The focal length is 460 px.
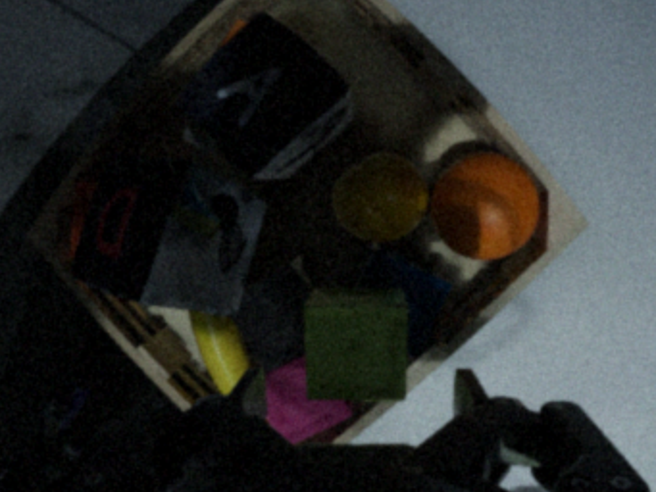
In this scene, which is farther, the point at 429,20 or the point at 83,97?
the point at 83,97

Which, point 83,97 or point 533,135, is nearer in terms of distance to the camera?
point 533,135

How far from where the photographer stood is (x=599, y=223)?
0.33 m

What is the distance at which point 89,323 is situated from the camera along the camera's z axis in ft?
3.81

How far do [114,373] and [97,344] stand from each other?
9.3 centimetres

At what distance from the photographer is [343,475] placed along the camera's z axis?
2.41 inches

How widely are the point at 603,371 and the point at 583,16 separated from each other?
11.96 inches

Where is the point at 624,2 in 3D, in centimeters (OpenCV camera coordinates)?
(24.7, -21.9, 30.6)

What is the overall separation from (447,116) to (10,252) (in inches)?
52.58

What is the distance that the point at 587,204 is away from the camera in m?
0.33

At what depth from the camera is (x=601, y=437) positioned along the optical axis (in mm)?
105

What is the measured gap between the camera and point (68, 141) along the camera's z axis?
3.672 feet

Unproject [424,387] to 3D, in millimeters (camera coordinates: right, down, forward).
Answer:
(76, 112, 350)

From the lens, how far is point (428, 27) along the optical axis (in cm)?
32.5

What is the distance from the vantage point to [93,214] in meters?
0.25

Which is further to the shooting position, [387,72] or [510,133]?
[387,72]

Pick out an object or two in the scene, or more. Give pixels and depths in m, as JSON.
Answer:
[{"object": "light green cube", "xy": [356, 360], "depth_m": 0.243}, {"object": "small yellow toy fruit", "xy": [368, 210], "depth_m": 0.283}, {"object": "orange toy fruit", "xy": [472, 189], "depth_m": 0.268}, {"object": "blue toy block", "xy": [378, 268], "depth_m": 0.289}, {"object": "patterned cube", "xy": [262, 100], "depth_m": 0.257}]

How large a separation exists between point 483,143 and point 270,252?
0.582ft
